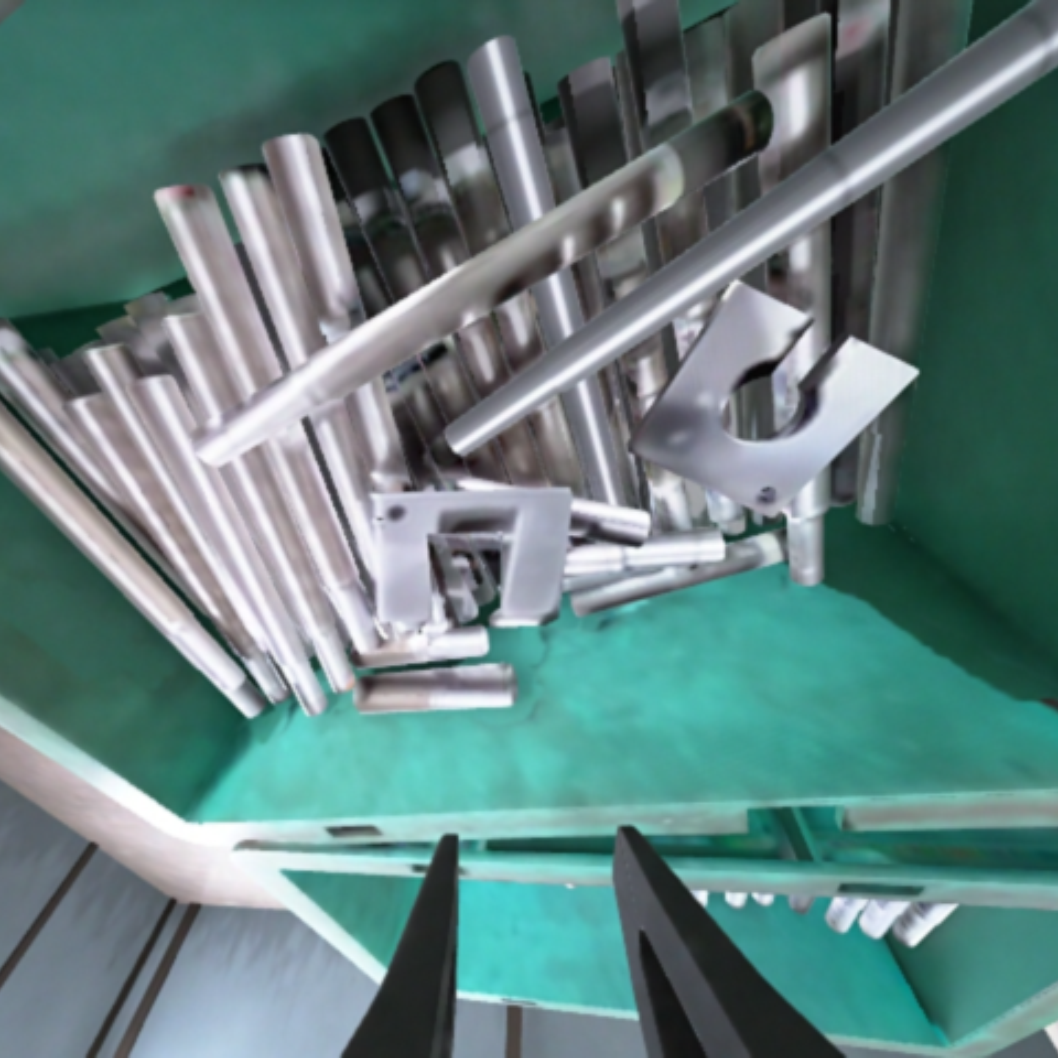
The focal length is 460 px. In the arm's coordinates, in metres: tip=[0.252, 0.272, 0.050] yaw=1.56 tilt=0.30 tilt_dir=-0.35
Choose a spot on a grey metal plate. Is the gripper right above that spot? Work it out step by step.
Grey metal plate: pixel (545, 547)
Going straight down, the gripper lands at: (536, 607)
Offset right in the image ≈ 0.001 m
Offset up in the image ≈ 0.024 m
Image right, in the arm's axes = (cos(yaw), sin(yaw)) = (cos(1.56), sin(1.56)) = (0.011, 1.000)
Image up, in the arm's axes = (-sin(yaw), cos(yaw)) = (-1.000, 0.011)
Move = offset right × image right + offset up × image up = 0.001 × (0.011, 1.000) + 0.024 × (-1.000, 0.011) = (-0.024, 0.001) m
Goal = tip + move = (0.252, 0.272) + (-0.024, 0.001) = (0.228, 0.273) m
Distance to move = √((-0.024)² + 0.001²) = 0.024 m
Lined up (within 0.02 m)? 0.024 ≥ 0.02, so no
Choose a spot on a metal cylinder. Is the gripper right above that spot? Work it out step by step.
Metal cylinder: pixel (585, 521)
Going straight down, the gripper lands at: (536, 607)
Offset right in the image ≈ 0.013 m
Offset up in the image ≈ 0.030 m
Image right, in the arm's axes = (cos(yaw), sin(yaw)) = (cos(1.56), sin(1.56)) = (0.011, 1.000)
Image up, in the arm's axes = (-sin(yaw), cos(yaw)) = (-1.000, 0.011)
Move = offset right × image right + offset up × image up = 0.013 × (0.011, 1.000) + 0.030 × (-1.000, 0.011) = (-0.030, 0.013) m
Goal = tip + move = (0.252, 0.272) + (-0.030, 0.013) = (0.222, 0.285) m
Distance to move = √((-0.030)² + 0.013²) = 0.033 m
Lined up (within 0.02 m)? 0.033 ≥ 0.02, so no
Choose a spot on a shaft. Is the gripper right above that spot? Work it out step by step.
Shaft: pixel (287, 552)
Going straight down, the gripper lands at: (536, 607)
Offset right in the image ≈ -0.077 m
Offset up in the image ≈ 0.020 m
Image right, in the arm's axes = (cos(yaw), sin(yaw)) = (cos(1.56), sin(1.56)) = (0.011, 1.000)
Image up, in the arm's axes = (-sin(yaw), cos(yaw)) = (-1.000, 0.011)
Move = offset right × image right + offset up × image up = -0.077 × (0.011, 1.000) + 0.020 × (-1.000, 0.011) = (-0.021, -0.077) m
Goal = tip + move = (0.252, 0.272) + (-0.021, -0.077) = (0.231, 0.195) m
Distance to move = √((-0.021)² + (-0.077)²) = 0.080 m
Lined up (within 0.02 m)? 0.080 ≥ 0.02, so no
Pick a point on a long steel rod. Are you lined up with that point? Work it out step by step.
Long steel rod: pixel (785, 206)
Going straight down, the gripper lands at: (536, 607)
Offset right in the image ≈ 0.040 m
Offset up in the image ≈ 0.106 m
Image right, in the arm's axes = (cos(yaw), sin(yaw)) = (cos(1.56), sin(1.56)) = (0.011, 1.000)
Image up, in the arm's axes = (-sin(yaw), cos(yaw)) = (-1.000, 0.011)
Move = offset right × image right + offset up × image up = 0.040 × (0.011, 1.000) + 0.106 × (-1.000, 0.011) = (-0.106, 0.041) m
Goal = tip + move = (0.252, 0.272) + (-0.106, 0.041) = (0.146, 0.313) m
Distance to move = √((-0.106)² + 0.041²) = 0.114 m
Lined up (within 0.02 m)? 0.114 ≥ 0.02, so no
